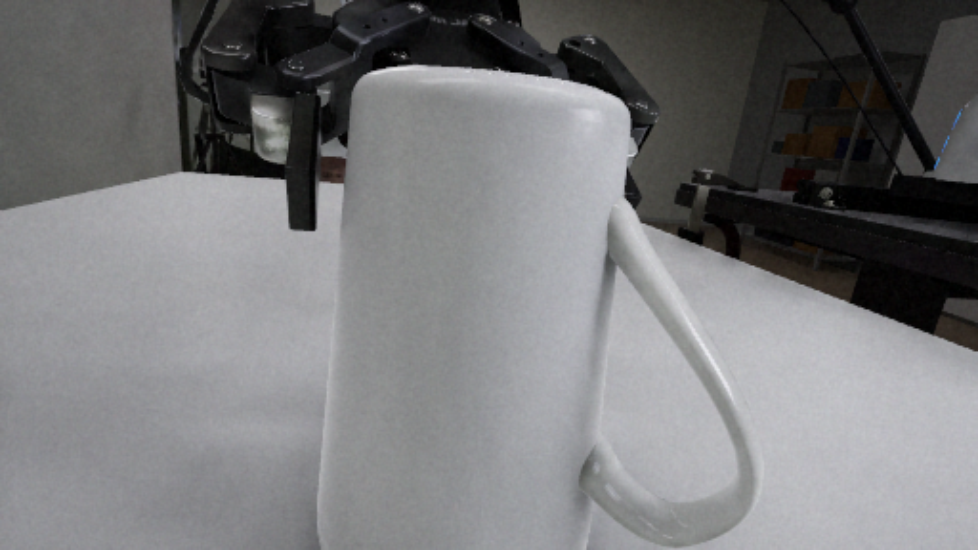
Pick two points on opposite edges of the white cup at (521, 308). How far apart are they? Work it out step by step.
True span ≈ 8.4 cm
Edge pixels: (334, 308), (693, 308)
Apparent span = 693 - 334 = 359 px
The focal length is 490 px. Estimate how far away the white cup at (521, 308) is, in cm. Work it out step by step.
Depth = focal length * true span / apparent span = 490 * 8.4 / 359 = 11.5 cm
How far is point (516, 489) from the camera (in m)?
0.11
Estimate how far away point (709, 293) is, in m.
0.45
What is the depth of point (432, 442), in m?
0.11
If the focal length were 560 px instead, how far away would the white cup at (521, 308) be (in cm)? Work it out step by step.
Depth = focal length * true span / apparent span = 560 * 8.4 / 359 = 13.1 cm
